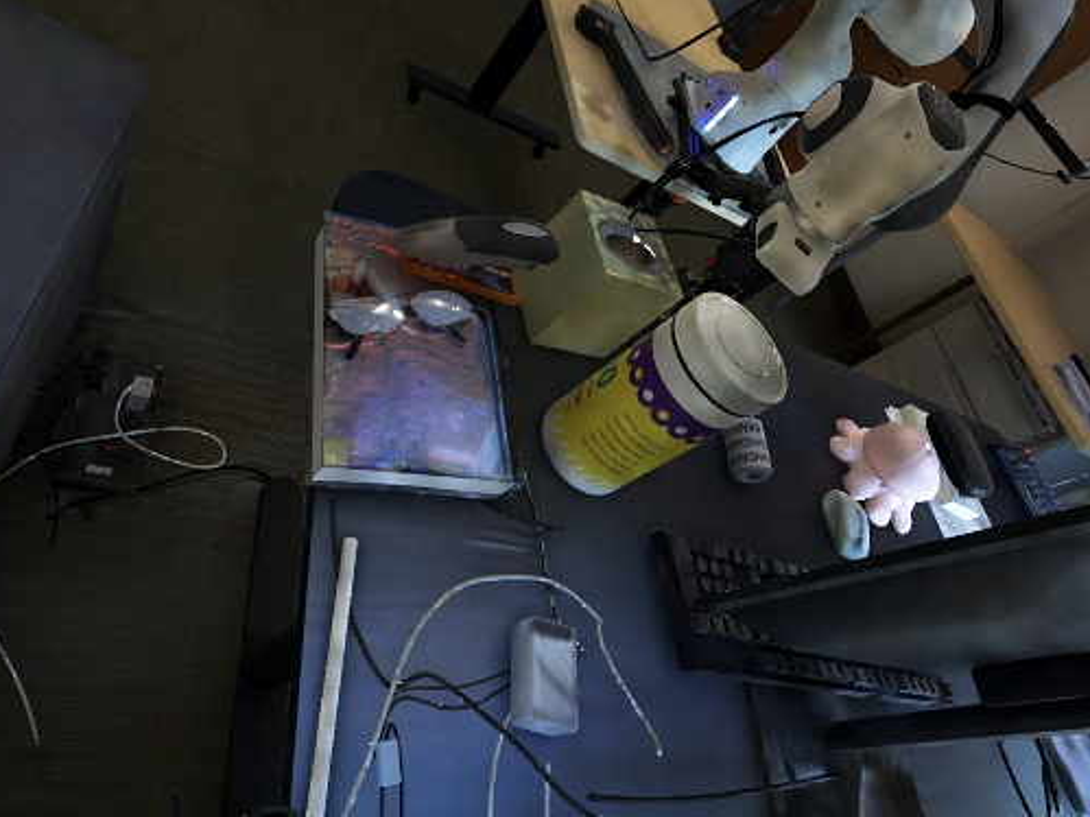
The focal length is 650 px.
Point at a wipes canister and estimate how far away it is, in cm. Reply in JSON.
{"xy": [691, 381], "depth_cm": 50.6}
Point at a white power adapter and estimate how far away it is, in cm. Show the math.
Position in the image: (555, 687)
Opposite edges: (511, 676), (576, 676)
Span in pixels = 576 - 511 = 65 px
Actual span ~ 4.9 cm
Depth = focal length * actual span / span in pixels = 650 * 4.9 / 65 = 49.0 cm
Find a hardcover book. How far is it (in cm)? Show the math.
Position in the image: (453, 420)
Opposite edges: (308, 353), (504, 356)
Span in pixels = sqrt((504 - 308)**2 + (356 - 353)**2) = 196 px
Actual span ~ 17.2 cm
Depth = focal length * actual span / span in pixels = 650 * 17.2 / 196 = 57.0 cm
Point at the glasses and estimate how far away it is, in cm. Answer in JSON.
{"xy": [385, 309], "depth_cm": 52.0}
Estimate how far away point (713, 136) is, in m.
1.158
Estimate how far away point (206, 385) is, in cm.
124.8
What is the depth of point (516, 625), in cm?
51.2
